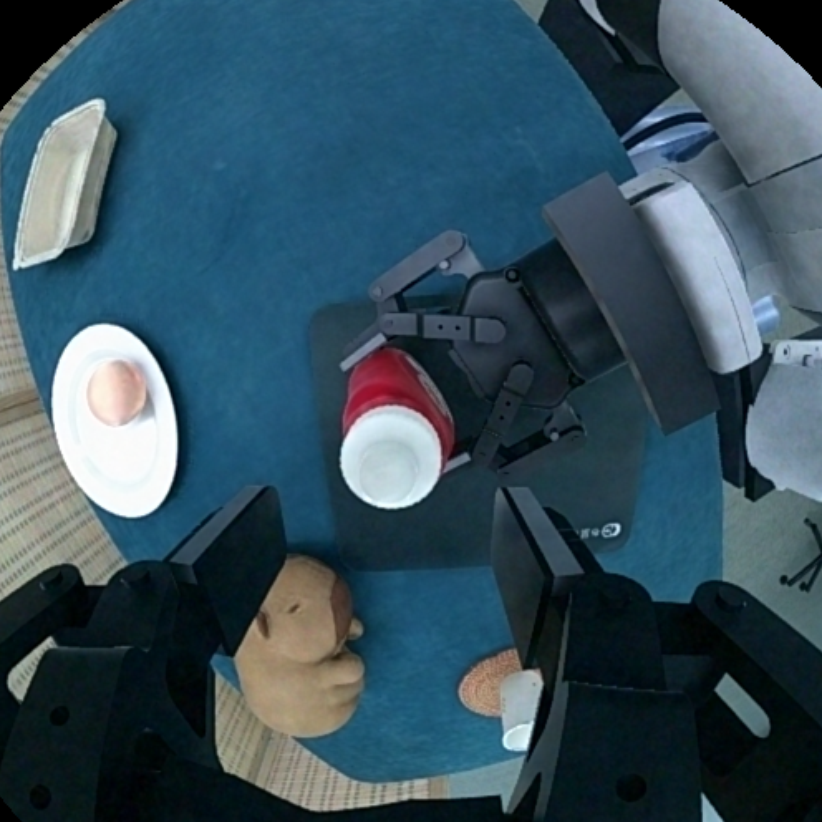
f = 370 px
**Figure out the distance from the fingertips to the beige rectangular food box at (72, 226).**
40.5 centimetres

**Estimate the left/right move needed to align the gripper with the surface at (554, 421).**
8.4 centimetres to the right

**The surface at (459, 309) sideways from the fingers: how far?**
2.9 centimetres to the right

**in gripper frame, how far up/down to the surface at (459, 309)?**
5.8 centimetres up

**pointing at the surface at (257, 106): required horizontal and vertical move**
14.1 centimetres to the left, 28.0 centimetres up

